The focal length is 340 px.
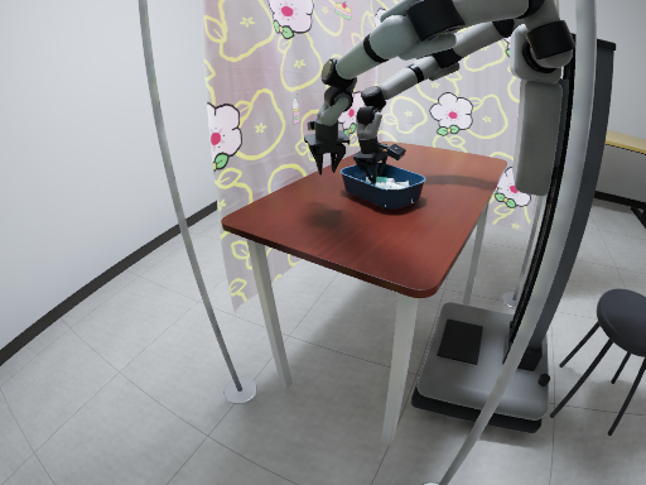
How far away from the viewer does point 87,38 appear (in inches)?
56.17

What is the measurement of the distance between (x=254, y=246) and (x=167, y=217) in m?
1.785

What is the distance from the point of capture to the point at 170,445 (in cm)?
100.1

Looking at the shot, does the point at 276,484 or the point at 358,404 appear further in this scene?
the point at 358,404

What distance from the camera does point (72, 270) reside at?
170.5cm

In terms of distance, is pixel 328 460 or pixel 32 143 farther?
pixel 32 143

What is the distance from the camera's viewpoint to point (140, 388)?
122.8 cm

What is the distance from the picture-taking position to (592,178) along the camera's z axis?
64.0 cm

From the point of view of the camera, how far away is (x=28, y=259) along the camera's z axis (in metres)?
1.413

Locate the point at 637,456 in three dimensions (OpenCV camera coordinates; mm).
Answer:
(1184, 804, 669)

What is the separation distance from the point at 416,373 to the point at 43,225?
212.1cm

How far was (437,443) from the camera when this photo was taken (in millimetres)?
969

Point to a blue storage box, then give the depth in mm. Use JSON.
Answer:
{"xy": [366, 188], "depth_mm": 887}

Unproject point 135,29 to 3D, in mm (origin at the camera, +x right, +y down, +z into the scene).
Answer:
(-1268, -1439, 1706)

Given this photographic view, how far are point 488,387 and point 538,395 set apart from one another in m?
0.180

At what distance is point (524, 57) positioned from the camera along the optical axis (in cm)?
56.0

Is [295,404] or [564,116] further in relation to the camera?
[295,404]

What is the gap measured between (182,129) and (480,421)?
2575 mm
